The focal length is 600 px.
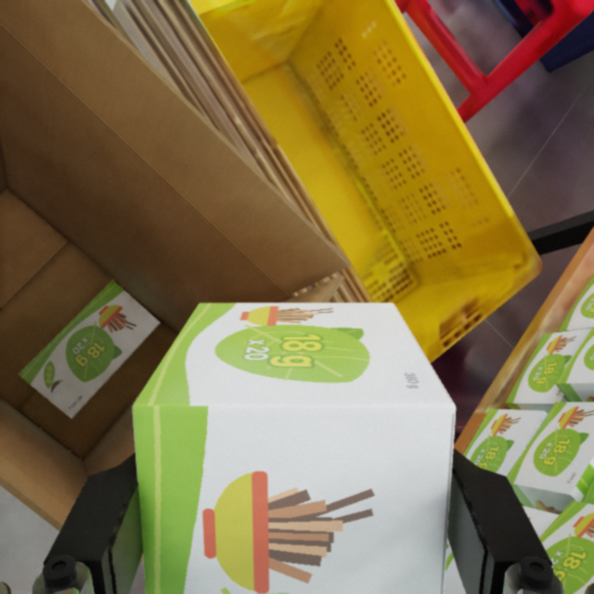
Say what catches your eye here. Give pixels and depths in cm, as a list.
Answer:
- white green product box (86, 344): 65.5 cm
- red stool (481, 87): 128.1 cm

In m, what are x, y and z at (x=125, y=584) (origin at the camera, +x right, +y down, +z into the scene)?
(-0.036, 0.061, 0.127)

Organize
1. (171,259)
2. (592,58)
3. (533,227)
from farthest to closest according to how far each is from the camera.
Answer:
(592,58), (533,227), (171,259)

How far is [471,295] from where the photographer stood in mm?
982

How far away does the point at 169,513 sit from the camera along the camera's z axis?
13.9 centimetres

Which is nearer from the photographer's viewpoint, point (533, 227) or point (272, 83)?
point (272, 83)

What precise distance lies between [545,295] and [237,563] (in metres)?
1.52

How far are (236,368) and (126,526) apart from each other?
4.5 centimetres

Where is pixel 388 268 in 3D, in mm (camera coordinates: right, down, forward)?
(183, -57, 1205)

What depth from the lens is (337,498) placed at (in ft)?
0.45

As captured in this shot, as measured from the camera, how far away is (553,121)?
1621 millimetres

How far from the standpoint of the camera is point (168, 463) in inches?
5.36

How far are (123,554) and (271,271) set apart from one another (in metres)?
0.33

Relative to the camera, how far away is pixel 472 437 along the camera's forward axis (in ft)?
1.91

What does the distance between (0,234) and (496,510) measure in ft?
2.38

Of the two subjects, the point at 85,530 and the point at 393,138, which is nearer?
the point at 85,530

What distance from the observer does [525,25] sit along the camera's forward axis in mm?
1590

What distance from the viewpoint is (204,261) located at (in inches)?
20.39
